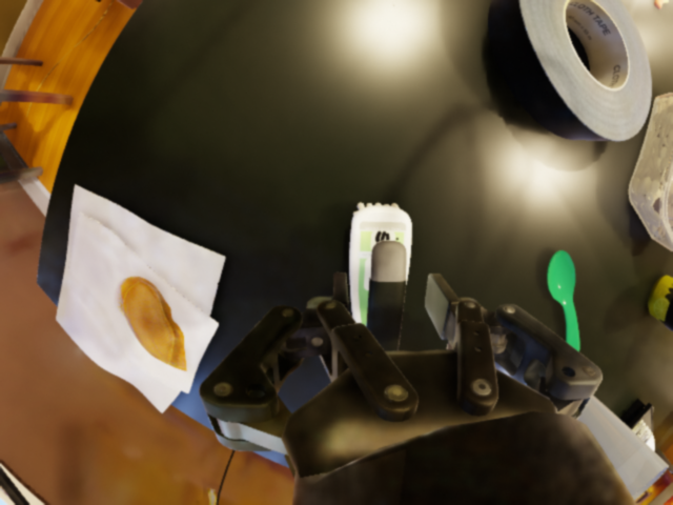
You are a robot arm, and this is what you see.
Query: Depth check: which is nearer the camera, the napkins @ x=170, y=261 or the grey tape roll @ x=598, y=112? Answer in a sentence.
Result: Between the napkins @ x=170, y=261 and the grey tape roll @ x=598, y=112, the lens is nearest to the grey tape roll.
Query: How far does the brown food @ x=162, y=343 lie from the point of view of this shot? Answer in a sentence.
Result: Relative to the camera, the brown food @ x=162, y=343 sits at a depth of 231 millimetres.
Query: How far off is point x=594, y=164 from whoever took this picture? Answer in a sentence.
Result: The range from the camera to point x=594, y=164 is 186 millimetres.
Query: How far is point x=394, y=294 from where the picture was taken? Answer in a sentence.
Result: The camera is separated from point x=394, y=294 by 153 millimetres.
